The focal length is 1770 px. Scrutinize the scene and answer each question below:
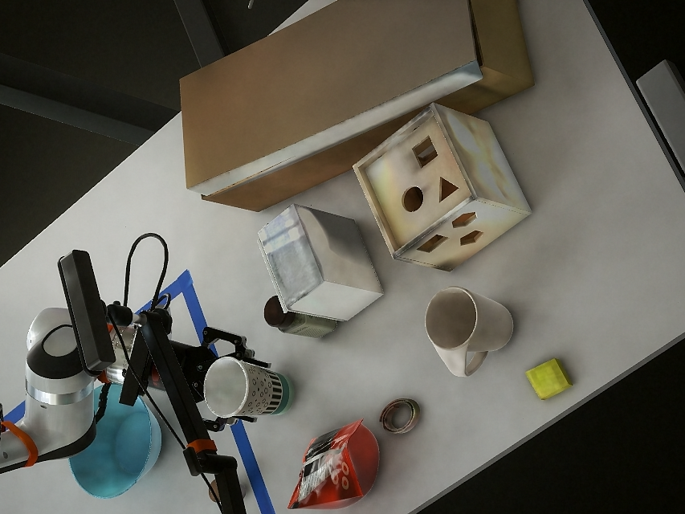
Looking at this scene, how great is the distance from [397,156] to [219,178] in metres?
0.292

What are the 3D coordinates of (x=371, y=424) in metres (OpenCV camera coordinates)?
(0.040, 0.230, 2.434)

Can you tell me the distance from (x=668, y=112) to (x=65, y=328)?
3.787 feet

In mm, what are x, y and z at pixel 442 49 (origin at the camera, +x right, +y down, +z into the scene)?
(129, -268, 2284)

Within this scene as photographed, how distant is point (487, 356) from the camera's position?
2.332 metres

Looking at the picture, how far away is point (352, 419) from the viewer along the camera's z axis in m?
2.455

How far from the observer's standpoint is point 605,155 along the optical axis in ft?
7.434

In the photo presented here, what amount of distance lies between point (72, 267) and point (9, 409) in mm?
700

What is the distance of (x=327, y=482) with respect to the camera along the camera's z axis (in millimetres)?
2367

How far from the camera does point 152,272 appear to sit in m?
2.741

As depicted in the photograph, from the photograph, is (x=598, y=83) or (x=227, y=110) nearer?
(x=598, y=83)

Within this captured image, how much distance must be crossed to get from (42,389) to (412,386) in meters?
0.511

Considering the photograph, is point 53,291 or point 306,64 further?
point 53,291

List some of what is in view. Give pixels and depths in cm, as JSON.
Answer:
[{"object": "white box", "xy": [339, 286], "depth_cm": 238.2}, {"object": "cream mug", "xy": [483, 332], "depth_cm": 224.5}, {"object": "patterned paper cup", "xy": [234, 393], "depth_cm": 251.8}, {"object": "rolled brown strap", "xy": [413, 405], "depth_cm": 237.9}, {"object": "wooden box", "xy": [502, 194], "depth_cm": 228.2}]

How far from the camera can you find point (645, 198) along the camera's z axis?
222.1 centimetres

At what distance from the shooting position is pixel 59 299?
2.862 meters

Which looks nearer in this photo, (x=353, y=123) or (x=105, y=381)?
(x=353, y=123)

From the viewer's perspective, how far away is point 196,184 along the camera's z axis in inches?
98.39
